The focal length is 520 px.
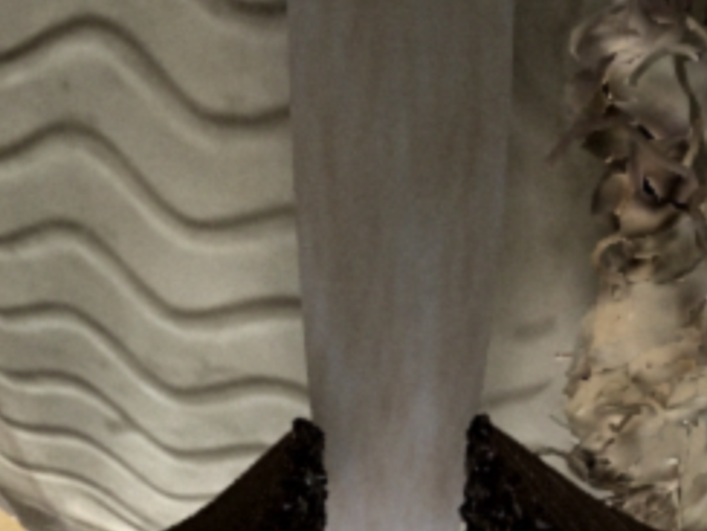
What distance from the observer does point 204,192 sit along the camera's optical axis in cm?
8.5

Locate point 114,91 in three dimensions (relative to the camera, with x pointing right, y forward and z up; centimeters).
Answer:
(-4.0, 7.8, 2.9)

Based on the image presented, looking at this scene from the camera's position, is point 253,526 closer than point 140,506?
Yes

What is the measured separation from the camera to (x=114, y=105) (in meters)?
0.079

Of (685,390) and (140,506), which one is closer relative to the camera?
(685,390)

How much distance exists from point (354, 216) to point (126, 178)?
0.146 feet

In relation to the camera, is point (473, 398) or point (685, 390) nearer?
point (685, 390)

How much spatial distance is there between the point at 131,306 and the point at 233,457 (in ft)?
0.138

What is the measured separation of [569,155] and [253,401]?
0.076 m

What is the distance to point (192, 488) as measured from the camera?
120 mm

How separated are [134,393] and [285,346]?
39 mm

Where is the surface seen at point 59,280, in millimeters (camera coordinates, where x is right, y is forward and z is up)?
(-60, 96, -4)

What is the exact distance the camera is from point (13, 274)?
0.097 metres

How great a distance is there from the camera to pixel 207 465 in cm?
11.5

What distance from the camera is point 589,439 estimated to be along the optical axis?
0.070 meters

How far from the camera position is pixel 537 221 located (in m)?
0.082

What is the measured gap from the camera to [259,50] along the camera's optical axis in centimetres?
7.4

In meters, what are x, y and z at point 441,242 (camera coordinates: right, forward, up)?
(0.012, 0.068, 0.003)

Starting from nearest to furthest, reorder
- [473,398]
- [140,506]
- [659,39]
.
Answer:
[659,39]
[473,398]
[140,506]

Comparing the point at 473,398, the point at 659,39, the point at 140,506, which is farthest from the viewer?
the point at 140,506

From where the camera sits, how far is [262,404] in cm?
10.4

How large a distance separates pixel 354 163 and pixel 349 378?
33mm
